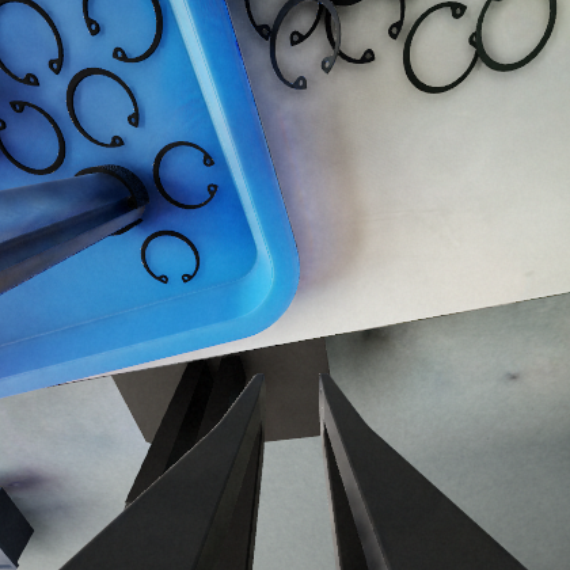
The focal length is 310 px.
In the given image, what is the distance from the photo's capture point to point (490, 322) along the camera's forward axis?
1064 mm

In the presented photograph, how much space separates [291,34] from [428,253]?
140 millimetres

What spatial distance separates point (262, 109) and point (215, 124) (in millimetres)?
26

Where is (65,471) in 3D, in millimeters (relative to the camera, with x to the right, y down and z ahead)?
(-1017, 861, 1466)

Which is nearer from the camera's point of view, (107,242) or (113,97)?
(113,97)

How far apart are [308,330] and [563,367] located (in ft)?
4.592

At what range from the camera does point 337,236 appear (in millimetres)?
187

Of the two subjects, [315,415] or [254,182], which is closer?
[254,182]

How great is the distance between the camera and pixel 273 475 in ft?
4.761

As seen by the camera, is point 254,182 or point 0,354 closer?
point 254,182

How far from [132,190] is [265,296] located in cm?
8.9

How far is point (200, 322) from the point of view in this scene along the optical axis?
0.181 m

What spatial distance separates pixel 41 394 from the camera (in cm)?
125.3

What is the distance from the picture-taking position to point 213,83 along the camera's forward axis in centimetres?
12.4

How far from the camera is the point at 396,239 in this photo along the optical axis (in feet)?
0.612

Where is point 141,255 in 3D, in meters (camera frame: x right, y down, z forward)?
(-0.088, -0.019, 0.189)

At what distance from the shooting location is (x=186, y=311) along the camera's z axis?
7.51 inches
